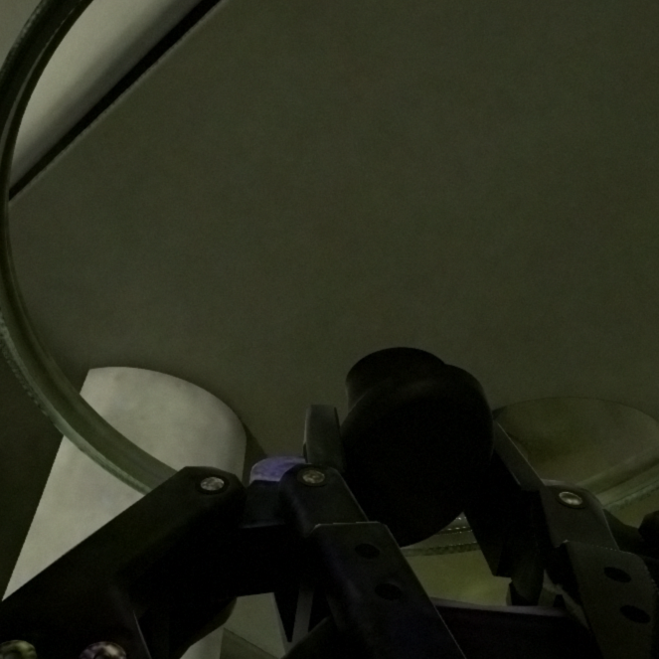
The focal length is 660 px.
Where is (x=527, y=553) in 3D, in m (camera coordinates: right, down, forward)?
(0.038, 0.043, 0.128)

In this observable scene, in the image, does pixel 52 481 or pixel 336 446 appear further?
pixel 52 481

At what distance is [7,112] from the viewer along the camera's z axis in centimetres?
14.3

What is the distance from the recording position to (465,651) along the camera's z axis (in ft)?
0.277

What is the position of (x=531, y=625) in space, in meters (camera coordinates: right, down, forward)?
(0.028, 0.041, 0.092)

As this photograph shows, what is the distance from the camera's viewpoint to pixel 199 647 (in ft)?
0.887

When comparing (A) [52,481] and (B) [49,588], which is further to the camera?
(A) [52,481]

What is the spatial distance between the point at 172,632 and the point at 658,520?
8.8 cm

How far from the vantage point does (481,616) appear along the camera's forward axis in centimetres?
9.2

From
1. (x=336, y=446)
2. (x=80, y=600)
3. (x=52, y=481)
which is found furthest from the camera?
(x=52, y=481)

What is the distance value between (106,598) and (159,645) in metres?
0.022

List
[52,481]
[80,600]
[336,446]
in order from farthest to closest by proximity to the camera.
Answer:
[52,481]
[336,446]
[80,600]

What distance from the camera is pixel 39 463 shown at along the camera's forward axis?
16.18 inches

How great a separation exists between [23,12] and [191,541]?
0.758 feet

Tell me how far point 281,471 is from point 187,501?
2.9 centimetres

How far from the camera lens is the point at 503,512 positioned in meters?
0.139

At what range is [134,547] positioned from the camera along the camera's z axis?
0.092 metres

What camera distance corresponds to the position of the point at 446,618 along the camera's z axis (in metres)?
0.090

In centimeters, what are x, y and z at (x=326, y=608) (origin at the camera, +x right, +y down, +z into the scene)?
(0.0, 4.2, 9.7)

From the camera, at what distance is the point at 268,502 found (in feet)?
0.393

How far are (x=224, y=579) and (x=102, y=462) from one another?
0.126 m

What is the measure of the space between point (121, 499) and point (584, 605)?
0.242m
